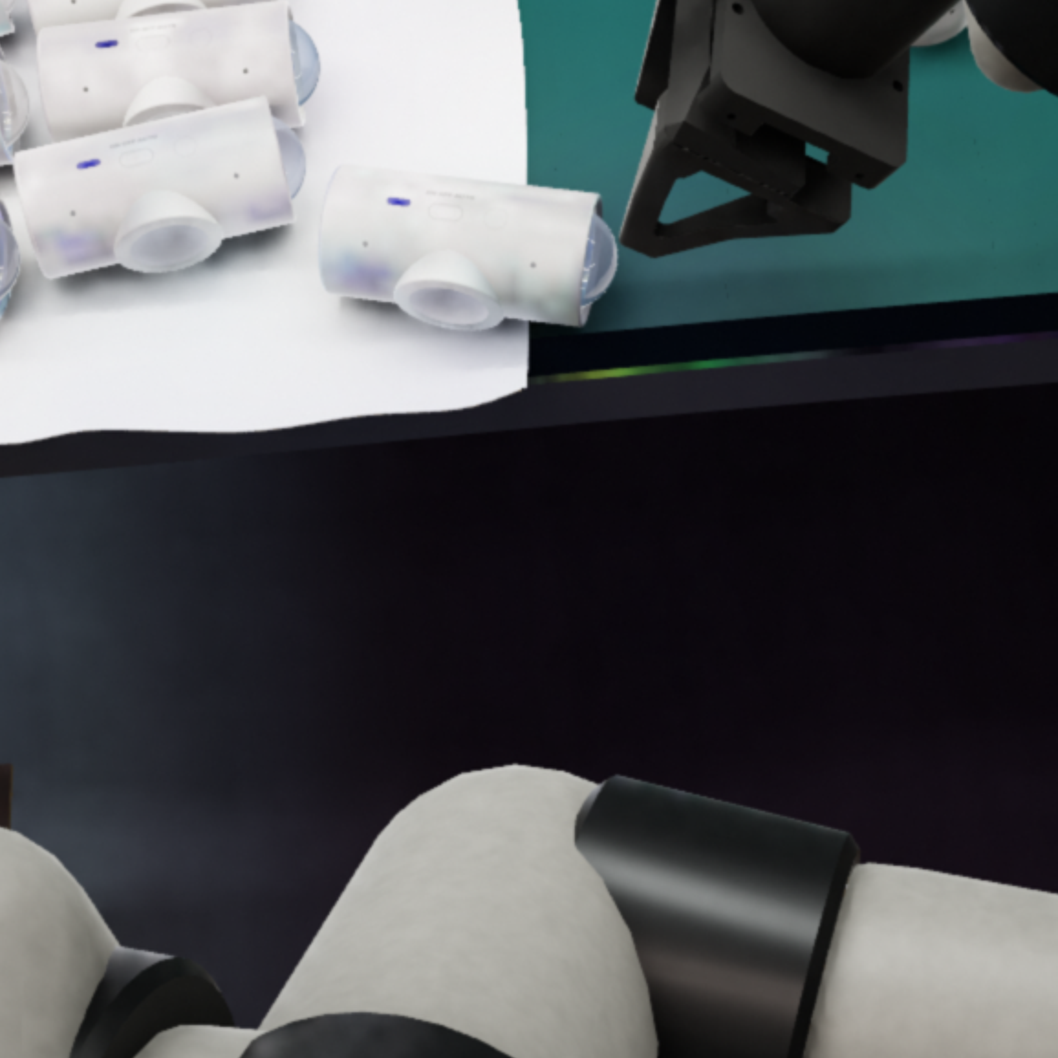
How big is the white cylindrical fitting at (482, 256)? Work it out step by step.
True size ≈ 10.6 cm
Edge pixels: (318, 236), (614, 272)
Size in pixels = √((614 − 318)² + (272 − 236)²) = 298 px
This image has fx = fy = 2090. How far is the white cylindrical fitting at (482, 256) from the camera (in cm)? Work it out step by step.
Depth = focal length × true size ÷ size in pixels = 2090 × 10.6 ÷ 298 = 74.3 cm
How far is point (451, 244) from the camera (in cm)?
73.5
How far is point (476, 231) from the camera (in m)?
0.73
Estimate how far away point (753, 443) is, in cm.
160.6
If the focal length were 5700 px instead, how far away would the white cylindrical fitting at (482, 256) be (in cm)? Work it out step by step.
Depth = focal length × true size ÷ size in pixels = 5700 × 10.6 ÷ 298 = 202.8 cm
